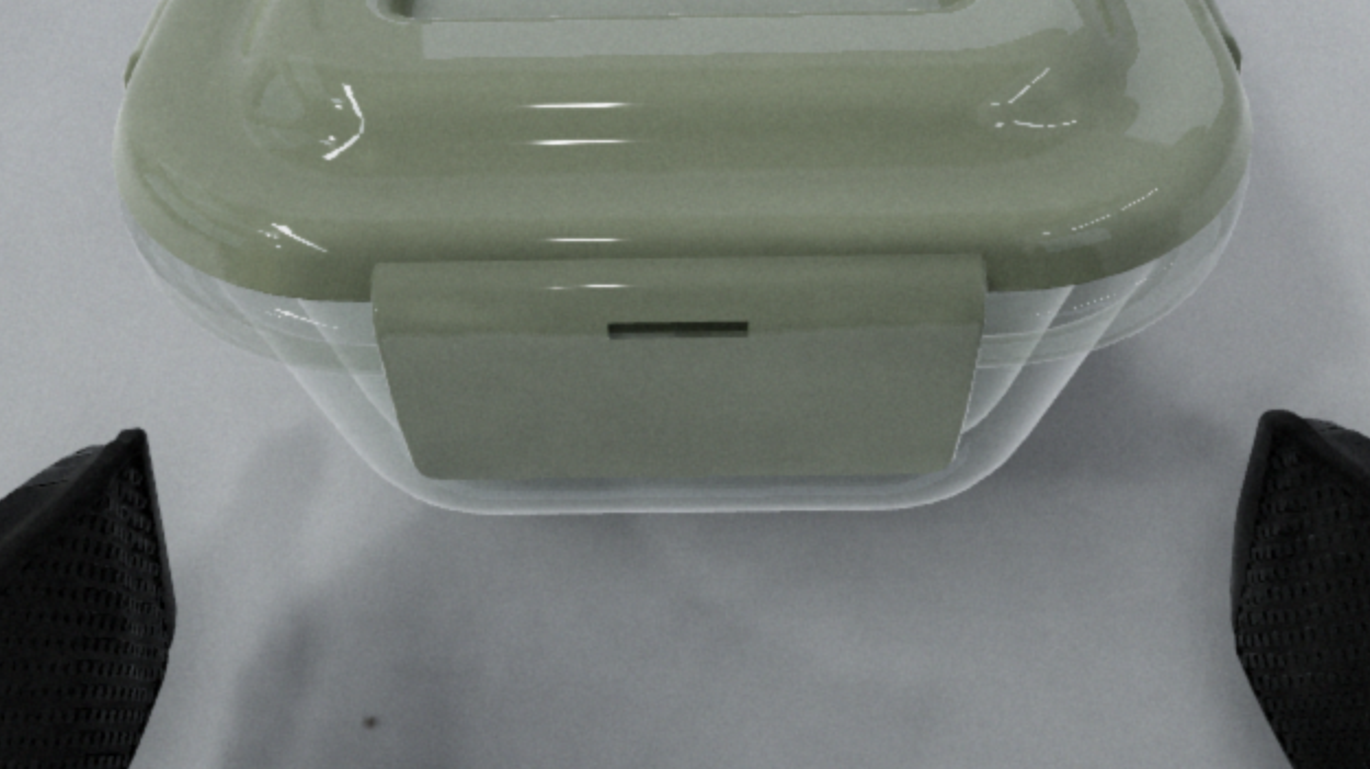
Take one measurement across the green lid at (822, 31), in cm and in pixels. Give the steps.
True size ~ 9.9 cm
Endpoints: (138, 40), (1229, 26)
Size in the image = sqrt((1229 - 138)**2 + (40 - 26)**2) = 1091 px
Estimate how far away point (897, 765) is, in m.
0.127
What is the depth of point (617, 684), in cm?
13.3
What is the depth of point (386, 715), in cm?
13.1
